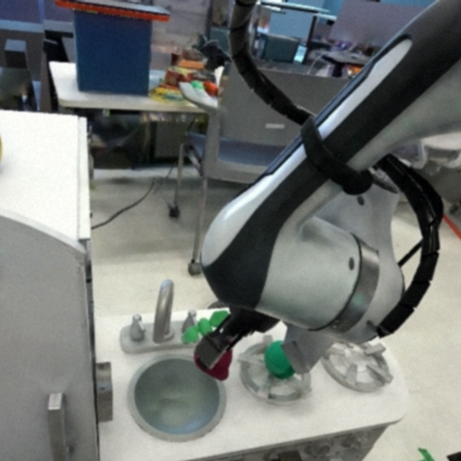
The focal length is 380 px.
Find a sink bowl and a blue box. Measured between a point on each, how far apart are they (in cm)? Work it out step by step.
Sink bowl: pixel (193, 394), depth ≈ 70.0 cm
Blue box: pixel (104, 57), depth ≈ 144.2 cm
Gap across the image ≈ 108.4 cm
Depth gap = 144.2 - 70.0 = 74.2 cm
Total distance = sqrt(gap across the image^2 + depth gap^2) = sqrt(108.4^2 + 74.2^2) = 131.4 cm
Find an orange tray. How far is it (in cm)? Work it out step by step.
Pixel: (136, 13)
Opposite edges: (55, 3), (169, 19)
Apparent size = sqrt((169 - 55)^2 + (19 - 3)^2) = 115 px
Physical size ≈ 39.6 cm
Depth = focal length * physical size / apparent size = 380 * 39.6 / 115 = 130.9 cm
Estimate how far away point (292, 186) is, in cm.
25.7
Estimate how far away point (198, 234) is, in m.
1.544
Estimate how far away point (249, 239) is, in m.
0.280
